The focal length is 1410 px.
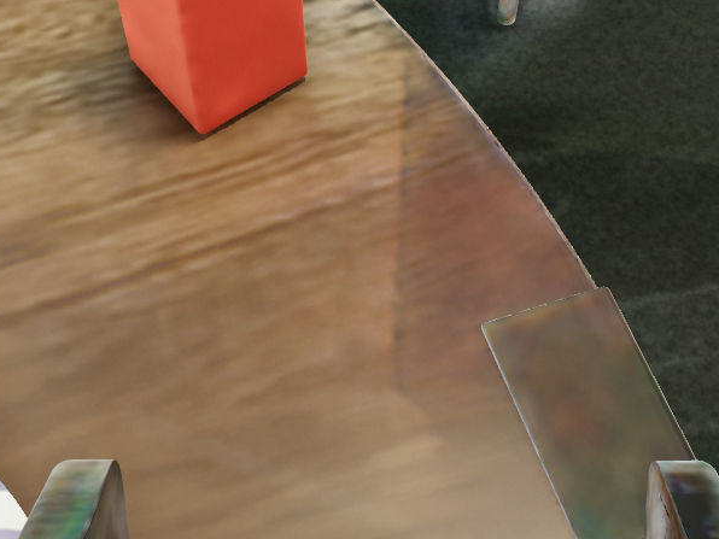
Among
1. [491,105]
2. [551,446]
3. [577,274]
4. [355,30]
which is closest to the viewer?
[551,446]

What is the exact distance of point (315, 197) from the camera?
30.2 cm

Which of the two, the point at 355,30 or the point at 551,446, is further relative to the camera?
the point at 355,30

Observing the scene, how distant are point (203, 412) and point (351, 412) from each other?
29 mm

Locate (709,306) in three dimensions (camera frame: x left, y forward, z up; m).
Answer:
(-0.383, 1.532, -0.041)

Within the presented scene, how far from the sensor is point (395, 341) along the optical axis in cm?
28.3

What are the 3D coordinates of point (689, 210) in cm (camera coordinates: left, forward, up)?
(-37.6, 160.0, 6.7)

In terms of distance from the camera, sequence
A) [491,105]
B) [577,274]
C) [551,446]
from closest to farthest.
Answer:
[551,446], [577,274], [491,105]

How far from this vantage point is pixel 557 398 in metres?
0.274

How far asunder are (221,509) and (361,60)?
0.369 feet

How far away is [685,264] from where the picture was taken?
5.123ft

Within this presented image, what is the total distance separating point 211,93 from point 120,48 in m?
0.036

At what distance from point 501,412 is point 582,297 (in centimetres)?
3.1

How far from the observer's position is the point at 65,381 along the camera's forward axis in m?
0.279

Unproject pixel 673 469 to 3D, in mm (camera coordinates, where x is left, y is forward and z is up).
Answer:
(-33, 147, -21)

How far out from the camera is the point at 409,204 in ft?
0.986

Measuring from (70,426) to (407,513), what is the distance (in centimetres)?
6.7

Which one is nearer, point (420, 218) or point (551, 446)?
point (551, 446)

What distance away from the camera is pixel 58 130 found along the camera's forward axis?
312mm

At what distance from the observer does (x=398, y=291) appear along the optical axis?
289mm

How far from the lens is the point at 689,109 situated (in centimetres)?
167.7

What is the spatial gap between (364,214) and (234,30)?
0.047m
